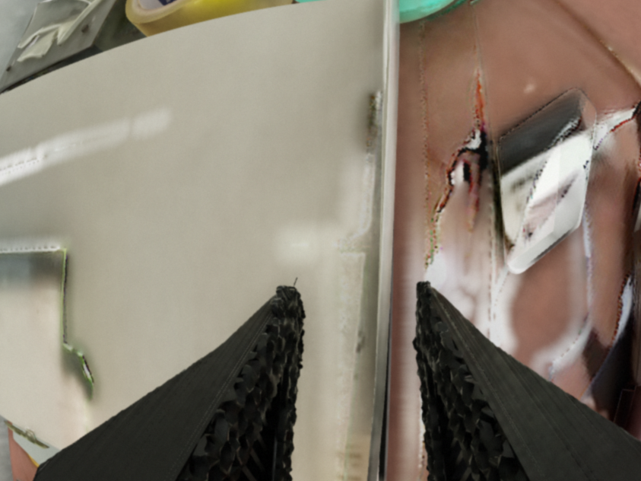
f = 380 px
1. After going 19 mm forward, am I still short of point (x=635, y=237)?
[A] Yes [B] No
A
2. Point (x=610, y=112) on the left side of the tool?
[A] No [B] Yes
A
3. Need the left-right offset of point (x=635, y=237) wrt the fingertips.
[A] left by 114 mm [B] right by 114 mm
B
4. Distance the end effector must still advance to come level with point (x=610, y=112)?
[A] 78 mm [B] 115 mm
A
